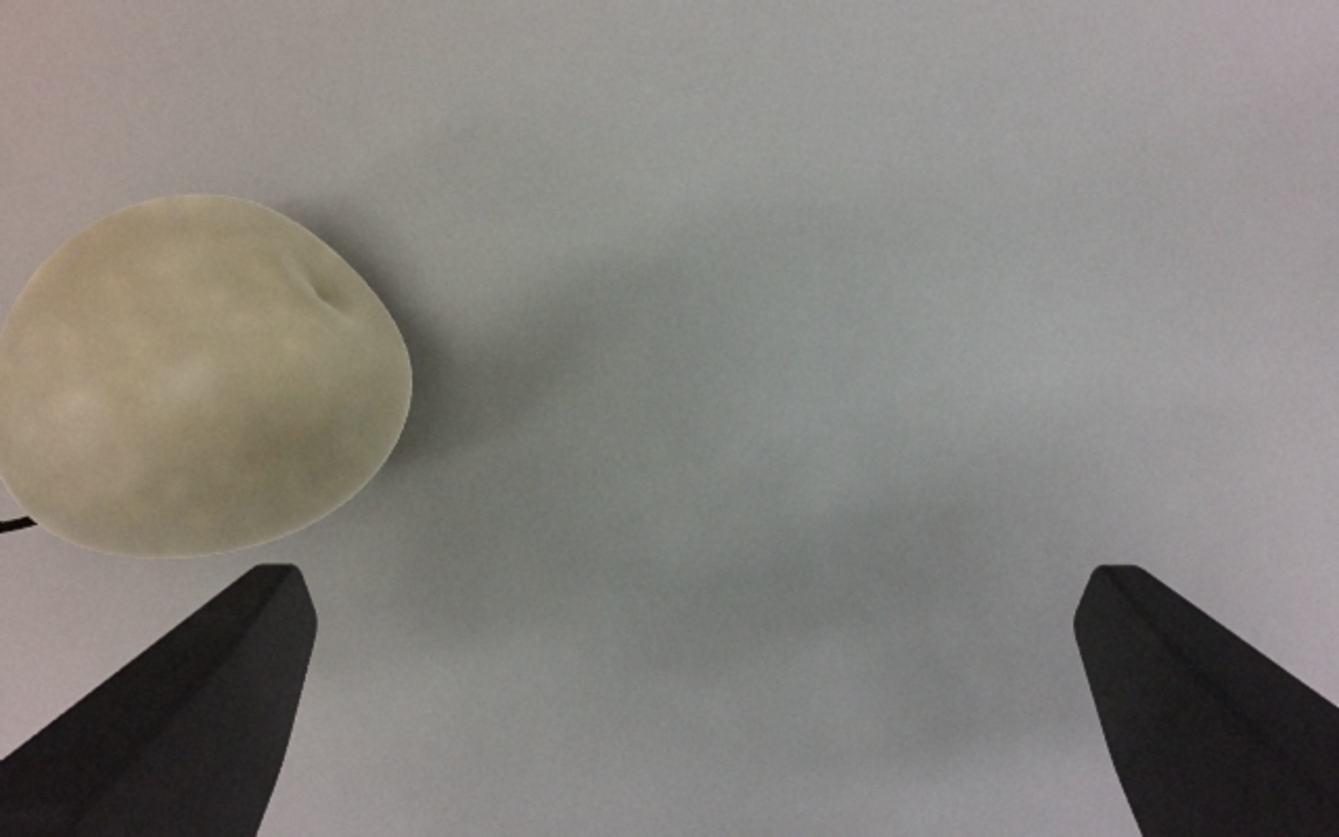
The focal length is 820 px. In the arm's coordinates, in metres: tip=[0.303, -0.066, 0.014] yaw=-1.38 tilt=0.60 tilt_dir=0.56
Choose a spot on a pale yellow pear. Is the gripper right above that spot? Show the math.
Pale yellow pear: pixel (162, 310)
Where the gripper would land: (785, 479)
Gap right in the image ≈ -0.102 m
Gap up in the image ≈ 0.035 m
Image right, in the arm's axes = (cos(yaw), sin(yaw)) = (cos(-1.38), sin(-1.38)) = (0.190, -0.982)
Image up, in the arm's axes = (-sin(yaw), cos(yaw)) = (0.982, 0.190)
Move = gap right * image right + gap up * image up = -0.102 * (0.190, -0.982) + 0.035 * (0.982, 0.190) = (0.015, 0.107) m
New position = tip + move = (0.303, -0.066) + (0.015, 0.107) = (0.318, 0.041) m
Length of the move = sqrt(0.015^2 + 0.107^2) = 0.108 m
Lined up (within 0.02 m)? 0.108 >= 0.02, so no
